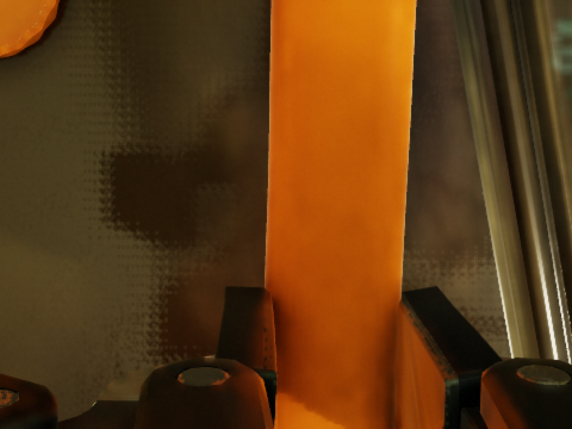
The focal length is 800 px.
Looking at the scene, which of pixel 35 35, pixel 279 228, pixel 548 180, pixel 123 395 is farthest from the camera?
pixel 548 180

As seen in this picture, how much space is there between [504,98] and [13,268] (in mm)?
107

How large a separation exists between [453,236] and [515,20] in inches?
1.79

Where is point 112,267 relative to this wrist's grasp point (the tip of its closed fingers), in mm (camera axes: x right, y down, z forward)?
(-42, -10, 41)

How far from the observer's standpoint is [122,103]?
15.8cm

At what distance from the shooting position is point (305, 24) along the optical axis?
107 millimetres

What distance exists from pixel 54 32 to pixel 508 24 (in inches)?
3.57

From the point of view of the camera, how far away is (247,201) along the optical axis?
0.532 ft

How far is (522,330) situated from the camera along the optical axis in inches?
6.72

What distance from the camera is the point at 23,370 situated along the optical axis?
0.545ft

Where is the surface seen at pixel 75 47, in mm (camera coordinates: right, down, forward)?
(-41, -33, 155)

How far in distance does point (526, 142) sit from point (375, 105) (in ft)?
0.23

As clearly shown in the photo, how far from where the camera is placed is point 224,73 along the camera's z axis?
15.7 cm

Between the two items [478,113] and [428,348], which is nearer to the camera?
[428,348]

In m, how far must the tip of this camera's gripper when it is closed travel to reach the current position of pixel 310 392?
0.009

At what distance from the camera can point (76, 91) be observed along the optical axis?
0.16 m

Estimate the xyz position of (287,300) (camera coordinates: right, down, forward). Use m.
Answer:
(0.000, 0.012, 0.114)

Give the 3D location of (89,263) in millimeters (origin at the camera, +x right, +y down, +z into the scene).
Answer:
(-40, 10, 163)

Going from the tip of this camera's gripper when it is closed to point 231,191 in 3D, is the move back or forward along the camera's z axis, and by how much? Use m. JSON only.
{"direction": "forward", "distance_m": 0.040}

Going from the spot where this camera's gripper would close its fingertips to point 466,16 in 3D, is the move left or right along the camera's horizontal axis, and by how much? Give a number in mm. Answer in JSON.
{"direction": "right", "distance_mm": 29}

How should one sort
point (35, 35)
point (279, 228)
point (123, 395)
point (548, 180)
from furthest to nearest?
point (548, 180) → point (35, 35) → point (279, 228) → point (123, 395)

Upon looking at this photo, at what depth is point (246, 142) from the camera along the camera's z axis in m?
0.16

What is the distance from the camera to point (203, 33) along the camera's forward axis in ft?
0.51

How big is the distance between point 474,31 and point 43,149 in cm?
9.0

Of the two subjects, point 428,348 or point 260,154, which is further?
point 260,154

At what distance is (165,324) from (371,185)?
73 millimetres
